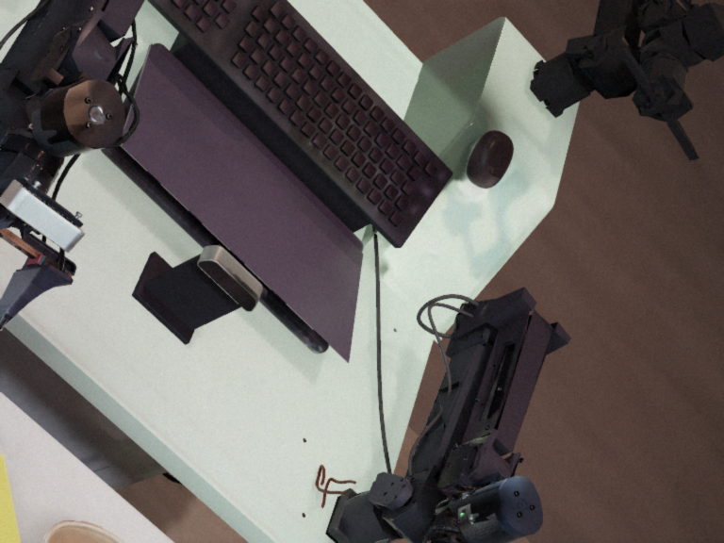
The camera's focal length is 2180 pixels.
Quick one: depth of the dark flat rectangular panel located at (249, 203)? (in m)
Answer: 2.36
Along the viewing direction, how far away is the computer mouse located at (484, 162)? (in m)
Answer: 2.54
how far away is the spot at pixel (508, 466) from the camera in this shot
(in m)
Answer: 2.23
Which of these is closer to the viewer: the spot at pixel (4, 351) or the spot at pixel (139, 3)?
Answer: spot at pixel (139, 3)
Next, the distance between the spot at pixel (4, 351) and the dark flat rectangular panel located at (249, 203). (in m)
Answer: 0.31
depth from camera for the spot at pixel (485, 430)
(in m)
Answer: 2.25
Compute the depth of the spot at pixel (154, 181) in camera coordinates. (in m)
Answer: 2.30
